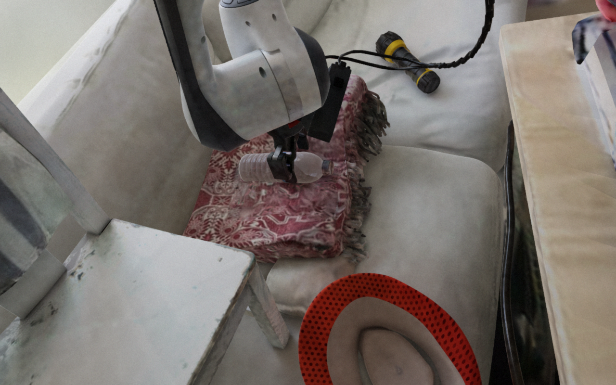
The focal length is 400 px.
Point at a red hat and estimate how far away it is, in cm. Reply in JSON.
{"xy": [356, 325], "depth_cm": 64.9}
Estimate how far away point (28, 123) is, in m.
0.494
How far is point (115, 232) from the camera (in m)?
0.615
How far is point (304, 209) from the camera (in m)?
0.758
